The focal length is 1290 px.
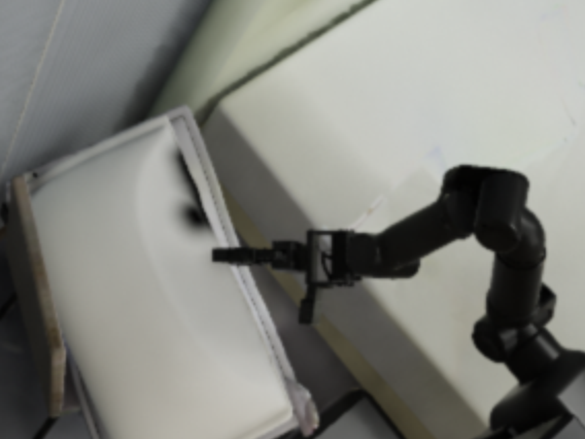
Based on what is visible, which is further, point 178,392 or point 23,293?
point 23,293

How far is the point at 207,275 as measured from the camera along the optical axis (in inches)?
94.51

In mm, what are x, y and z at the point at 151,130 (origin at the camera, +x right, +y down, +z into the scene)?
(-279, -175, 2525)

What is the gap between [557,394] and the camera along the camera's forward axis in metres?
2.24

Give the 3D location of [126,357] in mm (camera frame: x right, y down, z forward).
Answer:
(-307, 255, 2378)

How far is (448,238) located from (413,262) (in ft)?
0.51

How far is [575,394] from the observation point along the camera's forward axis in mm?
2256

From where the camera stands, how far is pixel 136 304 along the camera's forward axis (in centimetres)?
237.1

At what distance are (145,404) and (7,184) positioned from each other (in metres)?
0.67

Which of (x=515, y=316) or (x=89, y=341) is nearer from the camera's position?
(x=515, y=316)

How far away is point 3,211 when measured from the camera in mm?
2553

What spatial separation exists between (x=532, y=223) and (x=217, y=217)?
792 mm

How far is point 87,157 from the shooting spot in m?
2.57

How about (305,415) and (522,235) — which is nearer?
(522,235)

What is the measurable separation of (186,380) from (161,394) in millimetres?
58

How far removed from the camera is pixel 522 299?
2.22 meters

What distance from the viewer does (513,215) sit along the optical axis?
2086 millimetres
